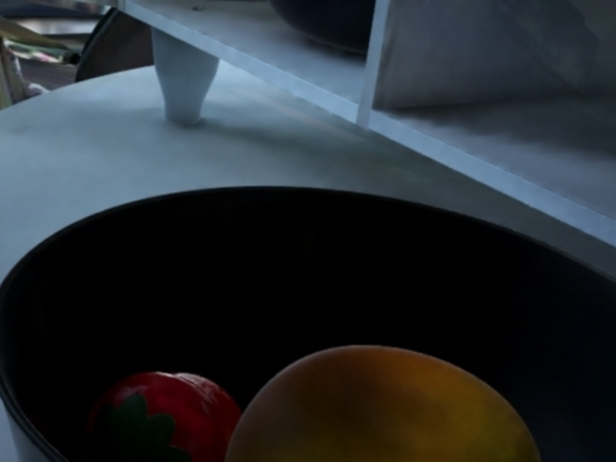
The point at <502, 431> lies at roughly 195 millimetres from the camera.
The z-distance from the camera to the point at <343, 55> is 482 millimetres.
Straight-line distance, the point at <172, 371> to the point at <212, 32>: 269 millimetres.
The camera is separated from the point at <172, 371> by 273 millimetres.
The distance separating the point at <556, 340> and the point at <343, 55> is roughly 258 millimetres.
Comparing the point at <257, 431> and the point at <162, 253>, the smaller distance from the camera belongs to the point at <257, 431>.
